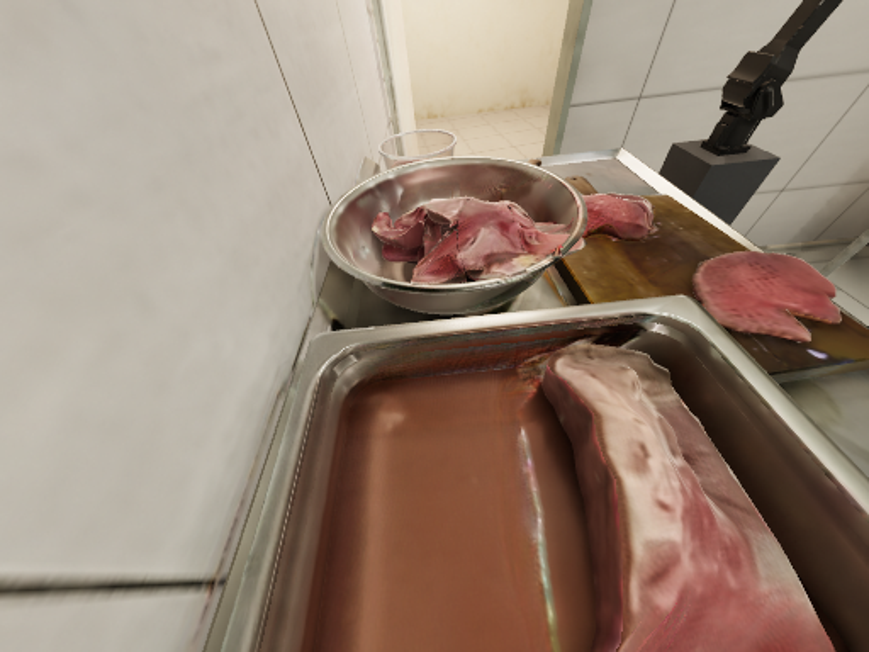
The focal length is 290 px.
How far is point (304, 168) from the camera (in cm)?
36.1
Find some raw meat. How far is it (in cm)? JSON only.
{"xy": [443, 257], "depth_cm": 30.2}
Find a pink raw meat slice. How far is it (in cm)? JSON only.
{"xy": [723, 286], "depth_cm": 33.5}
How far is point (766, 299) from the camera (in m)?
0.316
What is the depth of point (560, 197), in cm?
38.5
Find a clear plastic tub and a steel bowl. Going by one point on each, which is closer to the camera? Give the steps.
Clear plastic tub: at (437, 143), depth: about 57.9 cm
Steel bowl: at (433, 180), depth: about 49.3 cm
Comparison: 49.3 < 57.9
Answer: steel bowl
